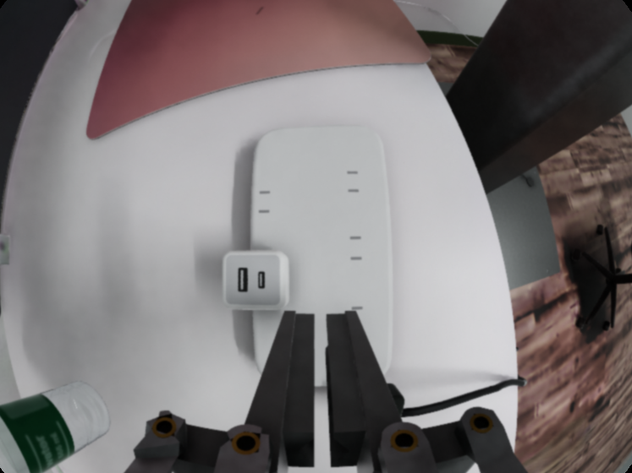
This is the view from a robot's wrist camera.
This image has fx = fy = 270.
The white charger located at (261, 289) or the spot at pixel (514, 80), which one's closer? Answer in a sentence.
Comparing how far the spot at pixel (514, 80) and the white charger located at (261, 289) are from the camera, the nearer is the white charger located at (261, 289).

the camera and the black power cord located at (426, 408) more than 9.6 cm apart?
yes

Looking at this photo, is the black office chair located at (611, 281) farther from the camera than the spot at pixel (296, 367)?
yes

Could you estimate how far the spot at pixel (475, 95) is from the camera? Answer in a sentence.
The spot at pixel (475, 95) has a depth from the camera of 27.6 cm.

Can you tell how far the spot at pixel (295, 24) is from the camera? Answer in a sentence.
From where the picture was taken, the spot at pixel (295, 24) is about 23.2 cm away.

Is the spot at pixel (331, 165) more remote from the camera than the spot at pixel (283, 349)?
yes

